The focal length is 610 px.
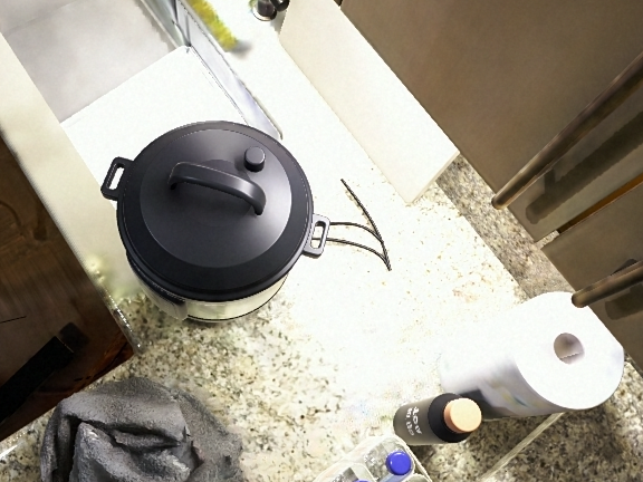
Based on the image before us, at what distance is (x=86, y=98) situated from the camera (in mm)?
1356

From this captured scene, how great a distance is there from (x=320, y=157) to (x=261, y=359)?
39.4cm

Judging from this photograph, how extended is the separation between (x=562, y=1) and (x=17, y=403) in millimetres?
1695

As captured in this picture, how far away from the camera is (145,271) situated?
0.82m

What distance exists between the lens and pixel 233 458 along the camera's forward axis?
0.95 m

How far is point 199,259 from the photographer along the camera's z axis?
805mm

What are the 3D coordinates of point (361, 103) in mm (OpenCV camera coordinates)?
(72, -251, 1107)

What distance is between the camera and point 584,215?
490mm

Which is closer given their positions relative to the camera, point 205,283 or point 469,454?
point 205,283

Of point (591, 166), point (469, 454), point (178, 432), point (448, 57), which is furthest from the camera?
point (469, 454)

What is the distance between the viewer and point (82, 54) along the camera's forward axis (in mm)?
1392

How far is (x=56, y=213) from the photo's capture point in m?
1.04

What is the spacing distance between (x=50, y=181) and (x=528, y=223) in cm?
85.9

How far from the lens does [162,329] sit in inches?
39.57

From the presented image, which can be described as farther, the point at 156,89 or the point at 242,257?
the point at 156,89

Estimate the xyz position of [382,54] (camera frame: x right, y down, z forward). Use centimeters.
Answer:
(5.3, -16.4, 53.3)

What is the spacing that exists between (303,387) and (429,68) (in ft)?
2.15

